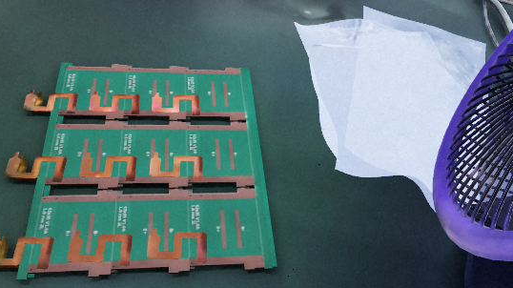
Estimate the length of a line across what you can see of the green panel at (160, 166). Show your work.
Physical size ≈ 13.1 cm
Opposite edges: (4, 173), (258, 163)
Apparent size = sqrt((258 - 4)^2 + (173 - 163)^2) = 254 px
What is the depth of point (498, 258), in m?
0.149
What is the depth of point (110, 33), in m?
0.350
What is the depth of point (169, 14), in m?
0.373
